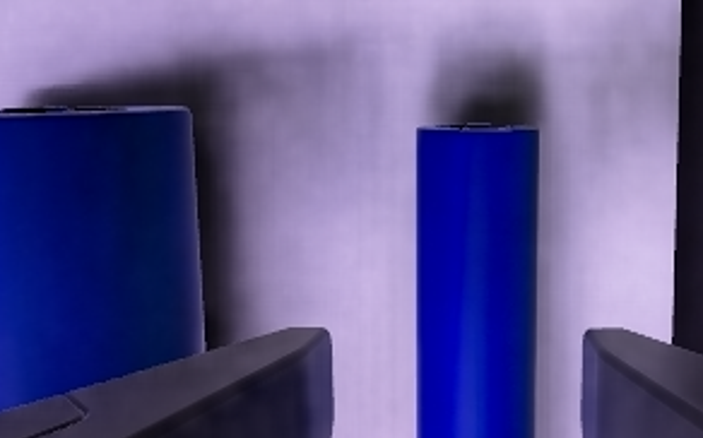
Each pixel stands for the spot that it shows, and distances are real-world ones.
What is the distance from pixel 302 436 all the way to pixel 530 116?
0.183 ft

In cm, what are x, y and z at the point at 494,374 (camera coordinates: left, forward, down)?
(-1.6, 11.7, 1.8)

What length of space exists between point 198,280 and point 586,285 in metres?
0.048

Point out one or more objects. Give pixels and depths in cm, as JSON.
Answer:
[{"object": "thin blue rod", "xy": [482, 342], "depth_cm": 11.6}]

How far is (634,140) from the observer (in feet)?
0.410

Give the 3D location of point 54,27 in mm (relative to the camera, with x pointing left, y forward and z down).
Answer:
(37, 133, -24)

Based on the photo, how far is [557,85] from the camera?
125 mm

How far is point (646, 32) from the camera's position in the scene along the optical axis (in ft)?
0.404

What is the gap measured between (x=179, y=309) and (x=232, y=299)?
21 millimetres

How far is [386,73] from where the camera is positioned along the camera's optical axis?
128 millimetres

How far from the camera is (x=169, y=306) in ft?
0.369

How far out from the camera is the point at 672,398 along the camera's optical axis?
66 mm

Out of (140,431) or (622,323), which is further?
(622,323)

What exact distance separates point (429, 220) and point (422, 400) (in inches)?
0.86

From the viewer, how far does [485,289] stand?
0.378 ft

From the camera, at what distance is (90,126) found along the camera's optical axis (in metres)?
0.104
